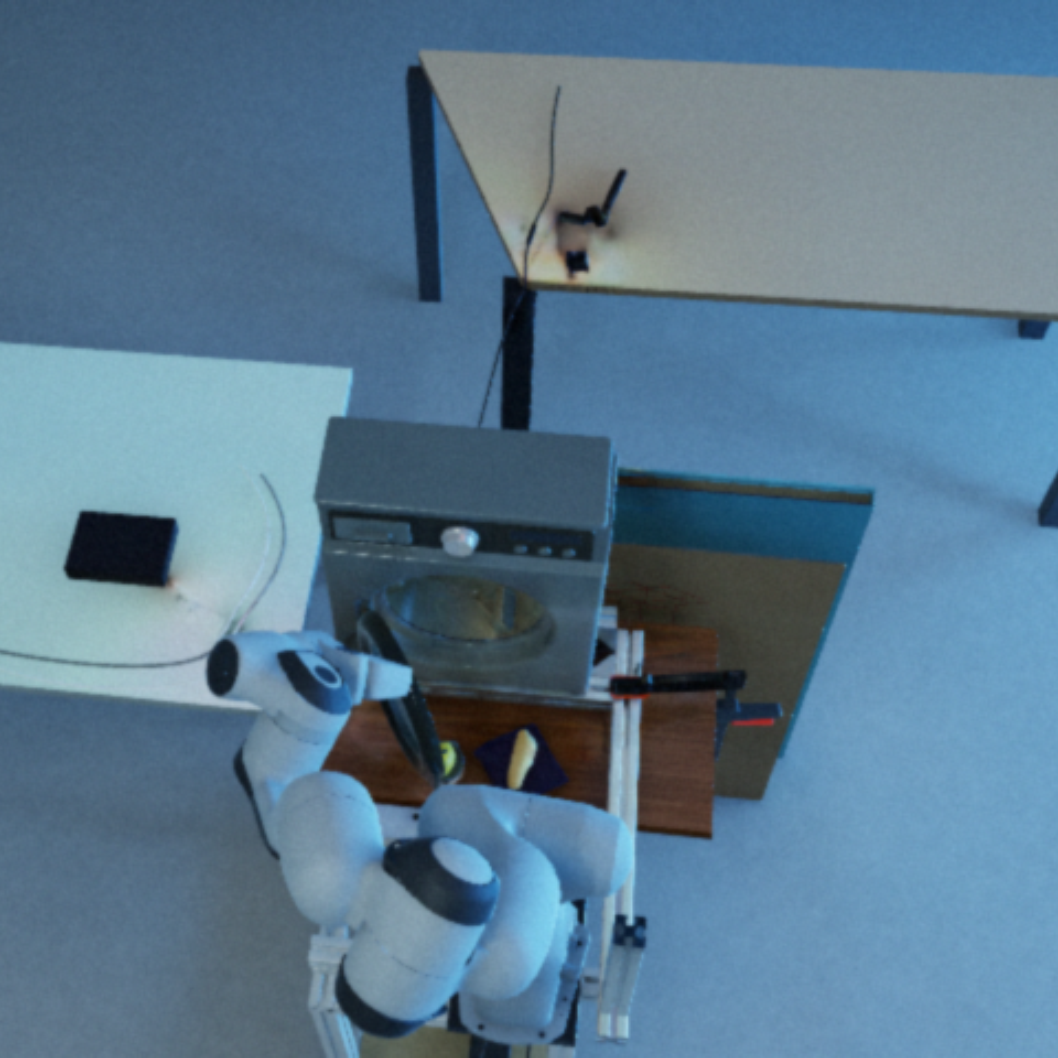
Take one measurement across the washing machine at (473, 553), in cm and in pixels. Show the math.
Actual size ≈ 38.7 cm
Endpoints: (322, 540), (608, 566)
Size in the image = sqrt((608 - 322)^2 + (566 - 540)^2) = 287 px
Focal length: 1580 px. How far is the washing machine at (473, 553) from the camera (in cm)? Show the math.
Depth = focal length * actual size / size in the image = 1580 * 38.7 / 287 = 213.1 cm
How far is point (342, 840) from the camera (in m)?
1.59
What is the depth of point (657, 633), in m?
2.48
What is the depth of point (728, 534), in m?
2.50
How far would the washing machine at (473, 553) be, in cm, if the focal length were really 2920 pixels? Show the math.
Depth = focal length * actual size / size in the image = 2920 * 38.7 / 287 = 393.7 cm
